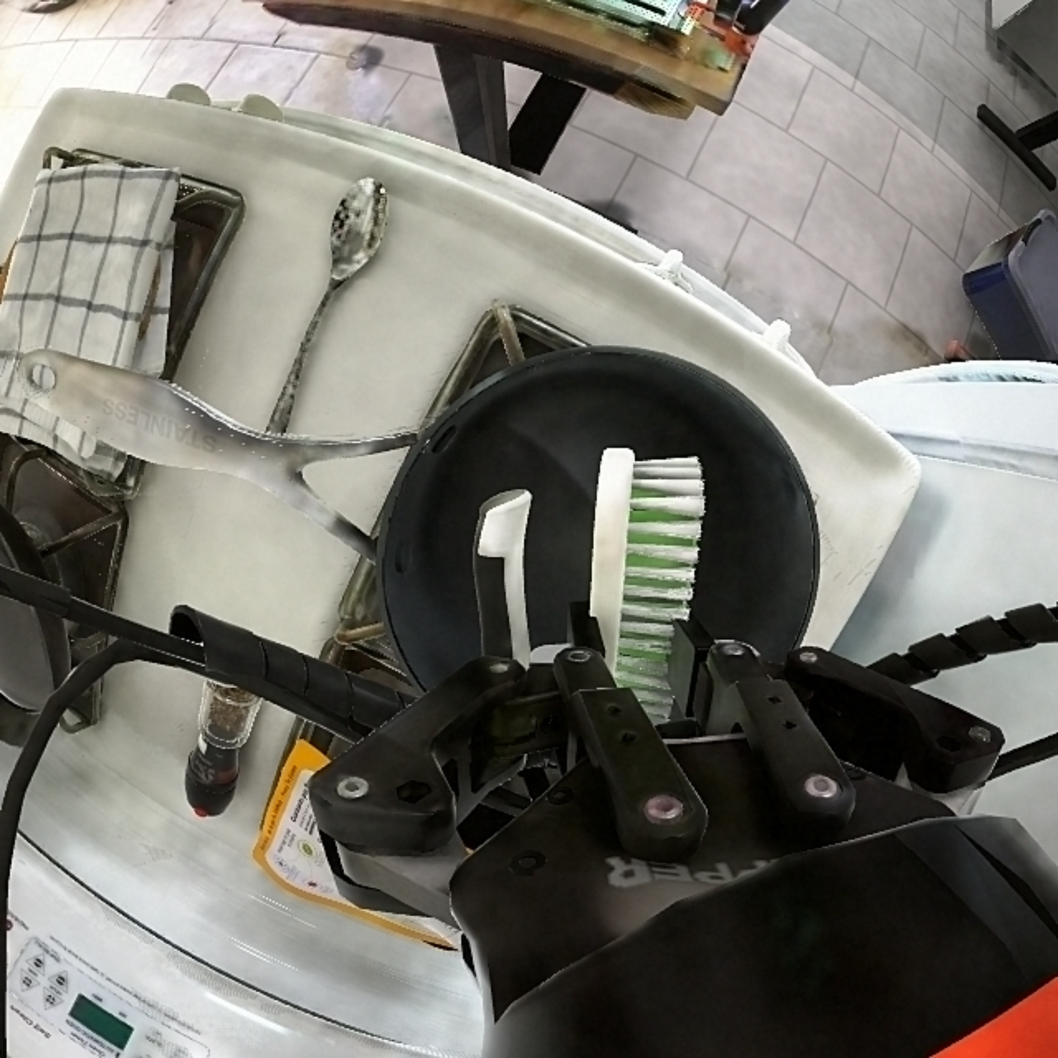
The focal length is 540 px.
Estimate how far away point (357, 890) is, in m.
0.074
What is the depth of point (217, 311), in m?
0.276
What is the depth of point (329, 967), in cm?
32.3
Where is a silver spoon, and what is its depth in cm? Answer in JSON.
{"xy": [356, 222], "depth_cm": 26.2}
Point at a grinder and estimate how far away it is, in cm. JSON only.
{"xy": [222, 769], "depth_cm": 30.4}
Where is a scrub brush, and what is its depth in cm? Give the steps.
Position in the image: (627, 584)
Endpoints: (591, 580), (692, 593)
Apparent span = √((692 − 591)² + (593 − 580)²) = 102 px
Real span ≈ 2.8 cm
Depth = focal length × real span / apparent span = 540 × 2.8 / 102 = 14.8 cm
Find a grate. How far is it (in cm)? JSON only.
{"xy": [509, 328], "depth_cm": 24.9}
